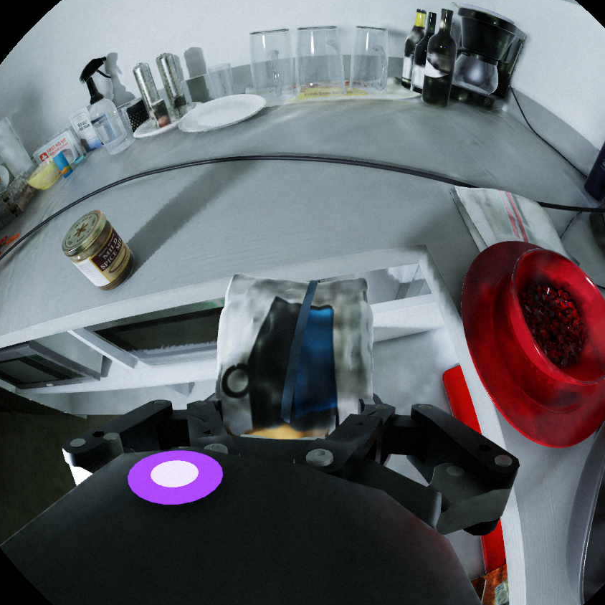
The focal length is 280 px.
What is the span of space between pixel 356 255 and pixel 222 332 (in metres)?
0.217

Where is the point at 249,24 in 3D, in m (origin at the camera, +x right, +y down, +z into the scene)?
(-0.177, -0.843, 0.519)

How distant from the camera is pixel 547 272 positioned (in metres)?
0.233

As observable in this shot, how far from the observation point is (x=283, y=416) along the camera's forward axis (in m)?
0.120

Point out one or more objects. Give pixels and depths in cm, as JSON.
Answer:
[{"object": "dark red chunks", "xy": [545, 323], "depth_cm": 21.6}, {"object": "black coffee maker", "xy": [488, 47], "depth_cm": 41.9}]

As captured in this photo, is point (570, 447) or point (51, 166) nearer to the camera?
point (570, 447)

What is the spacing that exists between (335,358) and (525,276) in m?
0.260

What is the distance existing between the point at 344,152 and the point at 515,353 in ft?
1.353

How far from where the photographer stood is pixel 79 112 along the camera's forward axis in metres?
0.542

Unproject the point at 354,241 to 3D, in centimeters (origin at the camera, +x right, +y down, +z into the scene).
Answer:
(6.2, -7.3, 32.1)

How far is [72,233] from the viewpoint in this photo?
26.2 centimetres

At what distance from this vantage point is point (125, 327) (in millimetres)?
479

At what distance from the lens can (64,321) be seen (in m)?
0.320

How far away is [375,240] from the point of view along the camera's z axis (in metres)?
0.320

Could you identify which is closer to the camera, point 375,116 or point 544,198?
point 544,198

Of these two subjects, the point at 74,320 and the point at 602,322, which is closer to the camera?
the point at 602,322

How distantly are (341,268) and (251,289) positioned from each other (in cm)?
19.7

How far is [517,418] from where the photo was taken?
0.580 ft
